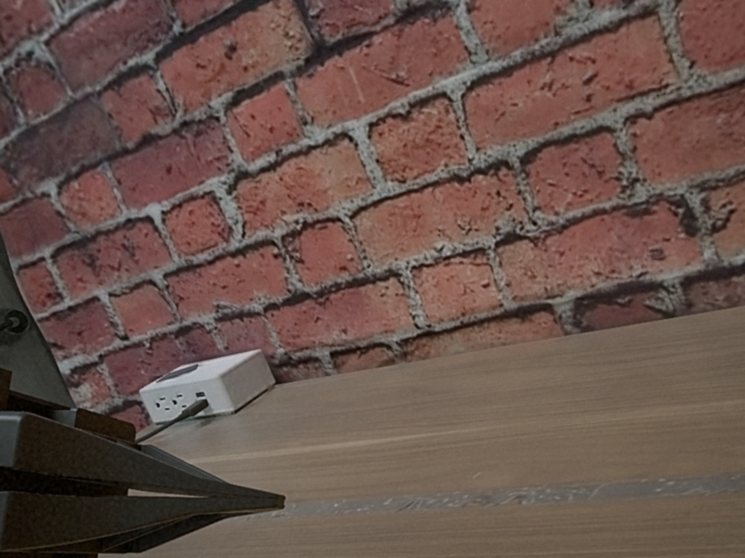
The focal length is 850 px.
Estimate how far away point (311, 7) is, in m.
0.755
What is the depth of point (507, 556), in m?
0.456
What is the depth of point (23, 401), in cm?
35.9
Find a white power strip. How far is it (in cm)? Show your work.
Location: (230, 396)
Edge pixels: (143, 402), (272, 376)
Size in the image = √((272 − 143)² + (402 − 376)²) = 132 px
True size ≈ 15.5 cm
Distance from the camera = focal length × true size ÷ size in the image = 850 × 15.5 ÷ 132 = 99.8 cm
